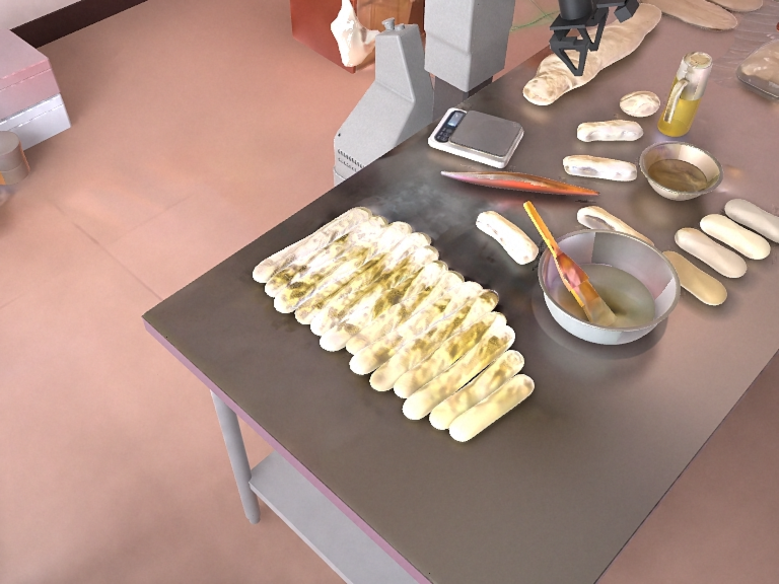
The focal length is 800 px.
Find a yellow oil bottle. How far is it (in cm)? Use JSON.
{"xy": [690, 91], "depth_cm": 164.1}
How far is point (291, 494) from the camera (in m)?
1.80
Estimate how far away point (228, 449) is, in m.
1.71
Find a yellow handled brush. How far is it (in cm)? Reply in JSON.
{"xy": [591, 308], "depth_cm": 136.4}
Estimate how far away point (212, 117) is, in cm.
307.4
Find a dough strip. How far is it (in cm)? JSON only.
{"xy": [358, 251], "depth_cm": 147.1}
